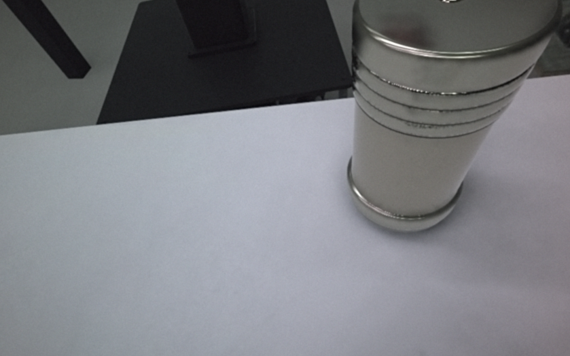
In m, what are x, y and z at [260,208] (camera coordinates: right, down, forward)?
(-0.011, 0.013, 0.140)

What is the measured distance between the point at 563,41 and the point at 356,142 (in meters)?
1.40

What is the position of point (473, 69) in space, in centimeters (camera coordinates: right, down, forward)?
(3.6, -2.1, 6.3)

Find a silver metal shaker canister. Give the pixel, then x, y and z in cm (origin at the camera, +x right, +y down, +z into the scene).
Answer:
[388,164], at (3.1, -0.4, 9.5)

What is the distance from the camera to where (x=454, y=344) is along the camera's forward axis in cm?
10.1

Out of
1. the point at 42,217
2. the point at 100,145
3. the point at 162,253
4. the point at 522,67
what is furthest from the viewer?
the point at 100,145

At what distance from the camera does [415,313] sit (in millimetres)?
107

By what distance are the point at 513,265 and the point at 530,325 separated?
0.064ft

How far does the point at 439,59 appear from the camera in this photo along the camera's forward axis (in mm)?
62

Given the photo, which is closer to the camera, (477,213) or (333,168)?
(477,213)

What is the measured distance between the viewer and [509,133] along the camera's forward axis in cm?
14.4

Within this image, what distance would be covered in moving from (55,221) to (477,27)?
0.590 feet

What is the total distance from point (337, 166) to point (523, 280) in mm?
79

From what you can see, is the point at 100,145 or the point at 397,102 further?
the point at 100,145

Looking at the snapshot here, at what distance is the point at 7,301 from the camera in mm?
131

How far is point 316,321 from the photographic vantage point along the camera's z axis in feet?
0.36

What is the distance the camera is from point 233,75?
73.3 centimetres

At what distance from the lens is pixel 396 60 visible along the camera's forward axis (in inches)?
2.64
